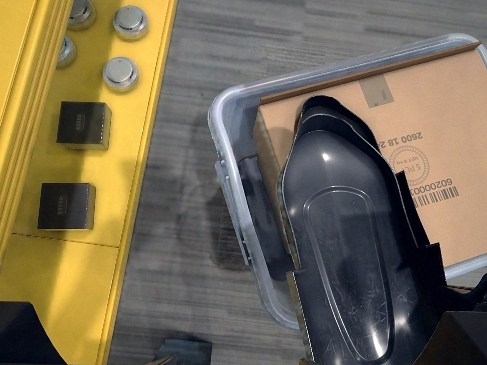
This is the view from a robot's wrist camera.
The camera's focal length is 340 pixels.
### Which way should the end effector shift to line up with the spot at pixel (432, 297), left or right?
From what I can see, right.

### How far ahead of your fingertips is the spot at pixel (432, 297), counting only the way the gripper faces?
About 17.0cm.

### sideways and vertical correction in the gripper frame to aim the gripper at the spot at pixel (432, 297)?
Shift 19.2cm to the right and 10.7cm down.

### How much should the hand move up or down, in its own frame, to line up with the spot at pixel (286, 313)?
Move 27.9cm down.

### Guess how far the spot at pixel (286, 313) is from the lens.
Looks like 55.8cm.

